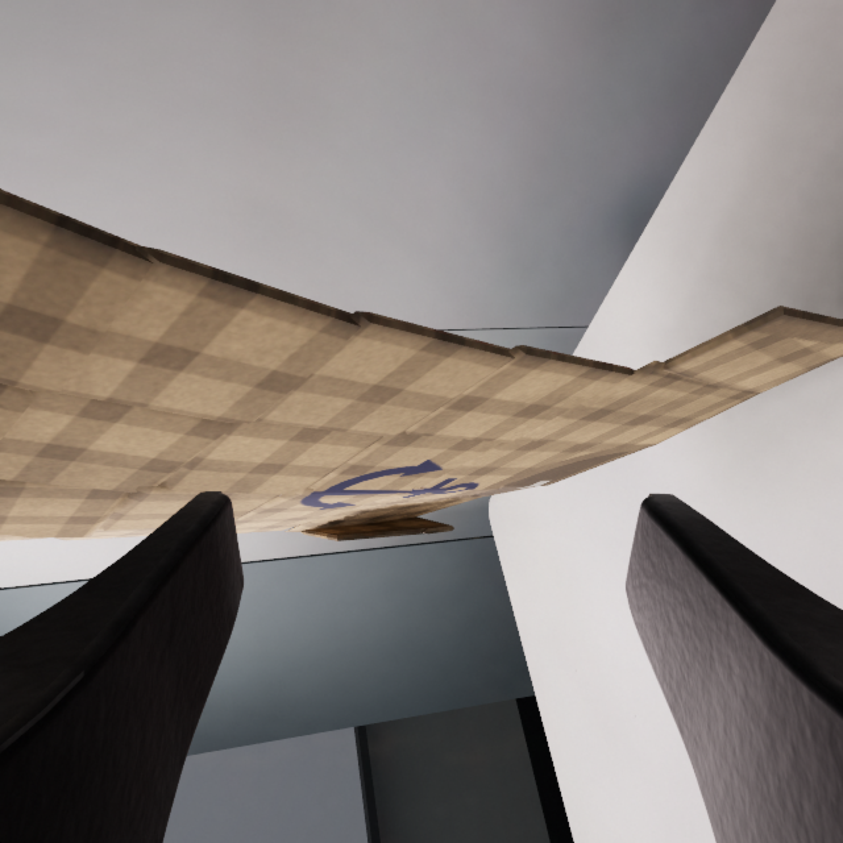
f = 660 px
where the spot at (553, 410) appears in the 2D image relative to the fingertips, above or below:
above
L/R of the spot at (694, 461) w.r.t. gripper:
right
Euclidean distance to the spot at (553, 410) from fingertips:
20.0 cm
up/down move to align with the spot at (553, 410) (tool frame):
down: 6.2 cm
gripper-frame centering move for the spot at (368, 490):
left: 3.2 cm, down: 12.9 cm
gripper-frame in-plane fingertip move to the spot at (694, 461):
right: 20.3 cm, down: 17.7 cm
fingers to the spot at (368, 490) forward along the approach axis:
21.5 cm
